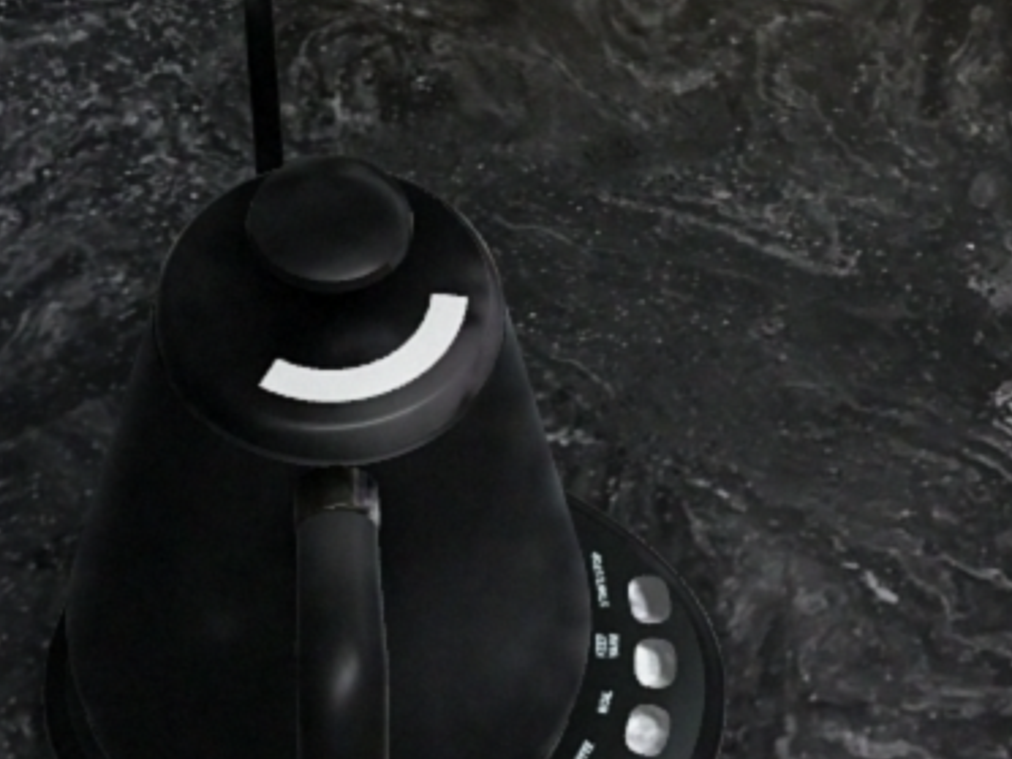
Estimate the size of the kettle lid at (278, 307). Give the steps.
Physical span ≈ 7.8 cm
Opposite edges: (155, 307), (503, 307)
Apparent span = 503 - 155 = 348 px
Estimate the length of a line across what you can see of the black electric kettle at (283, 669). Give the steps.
Physical span ≈ 13.5 cm
Opposite edges: (70, 669), (584, 669)
Apparent span = 584 - 70 = 514 px
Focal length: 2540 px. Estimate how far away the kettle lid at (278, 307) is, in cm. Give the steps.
Depth = focal length · physical span / apparent span = 2540 · 7.8 / 348 = 56.9 cm
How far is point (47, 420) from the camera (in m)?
0.782
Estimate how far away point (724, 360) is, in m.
0.806
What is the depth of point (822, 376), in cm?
80.5
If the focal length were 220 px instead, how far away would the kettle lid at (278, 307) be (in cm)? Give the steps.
Depth = focal length · physical span / apparent span = 220 · 7.8 / 348 = 4.9 cm
